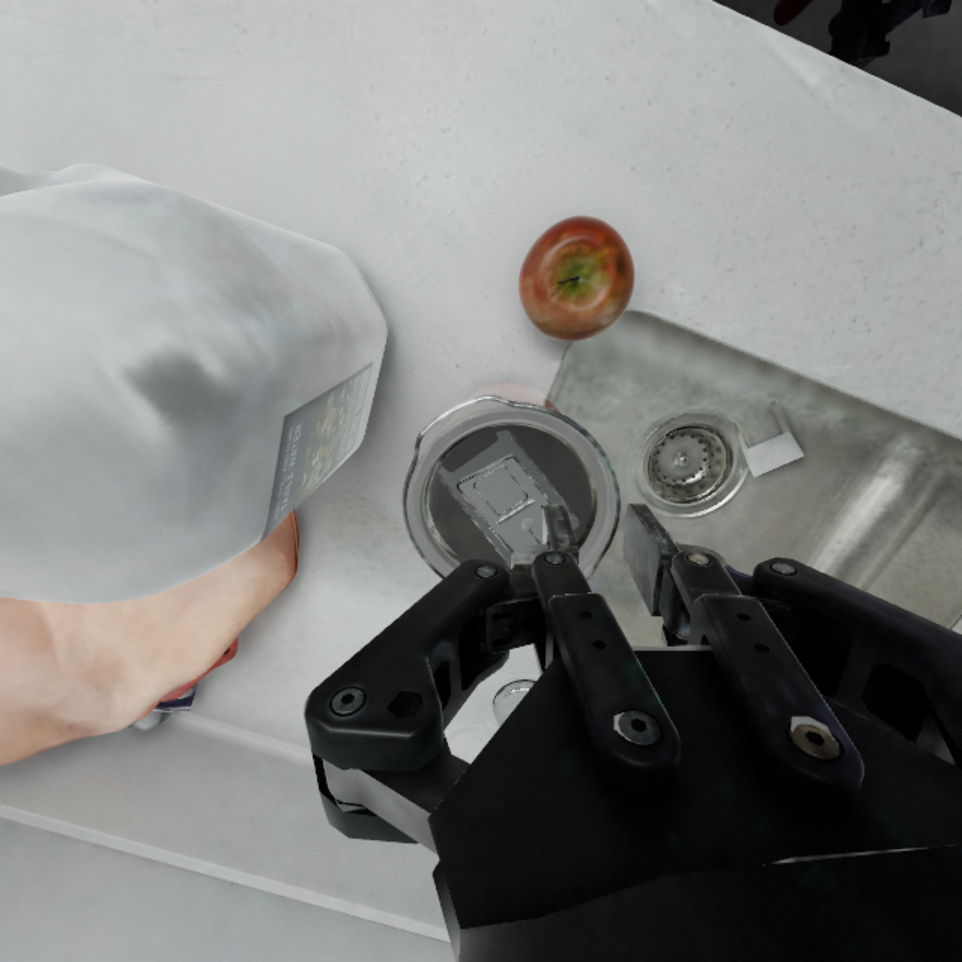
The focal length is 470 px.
Prompt: In the direction the gripper is pointing, how far off is the red apple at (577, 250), in mm? Just the number.
Response: 118

Prompt: To have my jaws aim straight at the red apple, which way in my camera view: up or down?
Response: up

Prompt: 190 millimetres forward along the gripper axis — would that still leave it short of the sink drain strainer? Return a boolean.
Response: true

Prompt: How much does the wrist need to advance for the fingertips to be even with the spot at (821, 472), in mm? Just the number.
Response: 320

Prompt: Does the sink drain strainer lie left or right of the jaws?
Response: right

Prompt: Tell me how the hand must move, in its own frame, to be at the spot at (651, 350). Answer in mm.
Response: right by 109, up by 33, forward by 320

